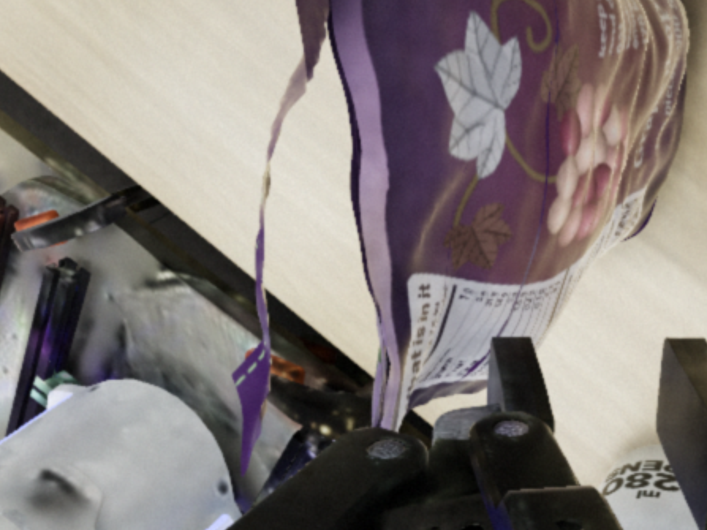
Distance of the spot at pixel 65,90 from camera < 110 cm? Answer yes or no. yes
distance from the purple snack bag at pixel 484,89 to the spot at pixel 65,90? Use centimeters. 36.4 cm
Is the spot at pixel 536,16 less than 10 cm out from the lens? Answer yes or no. no
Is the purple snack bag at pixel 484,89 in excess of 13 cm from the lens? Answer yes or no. yes
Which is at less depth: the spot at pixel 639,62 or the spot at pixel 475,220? The spot at pixel 475,220 is closest.
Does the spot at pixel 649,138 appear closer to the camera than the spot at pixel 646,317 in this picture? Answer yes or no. yes
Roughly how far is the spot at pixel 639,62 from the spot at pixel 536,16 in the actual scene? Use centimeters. It comes to 7.4 cm.
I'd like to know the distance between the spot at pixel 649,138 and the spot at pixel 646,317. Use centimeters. Roughly 9.9 cm.
